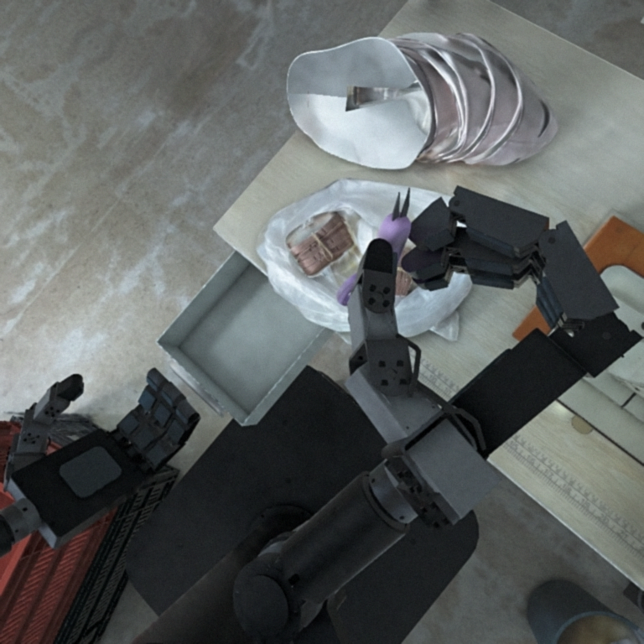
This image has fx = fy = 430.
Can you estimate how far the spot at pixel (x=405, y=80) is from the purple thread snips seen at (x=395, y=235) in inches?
18.1
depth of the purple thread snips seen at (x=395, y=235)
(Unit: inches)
10.1
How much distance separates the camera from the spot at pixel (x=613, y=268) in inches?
21.1
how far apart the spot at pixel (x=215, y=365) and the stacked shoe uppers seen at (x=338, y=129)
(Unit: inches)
16.8
